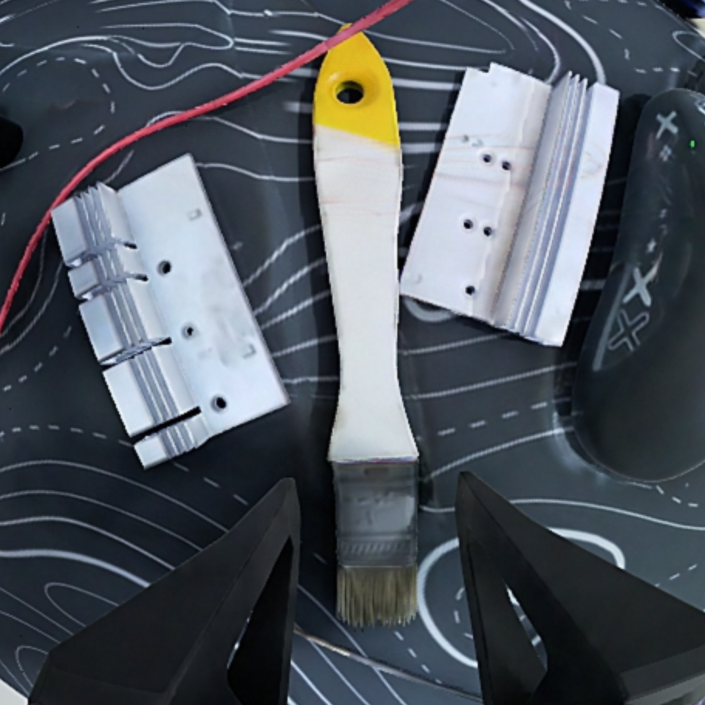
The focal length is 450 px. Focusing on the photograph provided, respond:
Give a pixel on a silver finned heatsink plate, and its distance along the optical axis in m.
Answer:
(506, 107), 0.111 m

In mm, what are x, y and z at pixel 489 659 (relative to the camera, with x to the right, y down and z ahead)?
(29, 64, 77)

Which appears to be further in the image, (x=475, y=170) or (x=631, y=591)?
(x=475, y=170)

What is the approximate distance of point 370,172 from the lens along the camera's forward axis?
0.357 ft

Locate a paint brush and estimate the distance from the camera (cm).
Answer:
[370,265], 11.0 cm

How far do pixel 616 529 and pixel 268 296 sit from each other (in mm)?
131

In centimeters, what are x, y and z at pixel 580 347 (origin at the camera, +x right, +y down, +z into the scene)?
(6.6, -0.2, 12.0)

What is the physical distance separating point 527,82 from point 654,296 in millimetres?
70

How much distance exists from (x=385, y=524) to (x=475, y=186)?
9.3cm

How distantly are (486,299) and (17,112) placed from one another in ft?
0.567

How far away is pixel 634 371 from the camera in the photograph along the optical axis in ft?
0.324

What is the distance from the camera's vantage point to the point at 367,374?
0.363 ft

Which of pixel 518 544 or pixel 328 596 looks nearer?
pixel 518 544

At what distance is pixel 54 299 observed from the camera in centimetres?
12.2

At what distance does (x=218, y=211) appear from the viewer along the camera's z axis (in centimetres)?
11.9

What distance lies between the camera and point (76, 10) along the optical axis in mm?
114

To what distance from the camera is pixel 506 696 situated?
0.071m

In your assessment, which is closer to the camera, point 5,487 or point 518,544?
point 518,544

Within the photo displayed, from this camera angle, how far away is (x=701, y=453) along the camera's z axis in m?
0.102
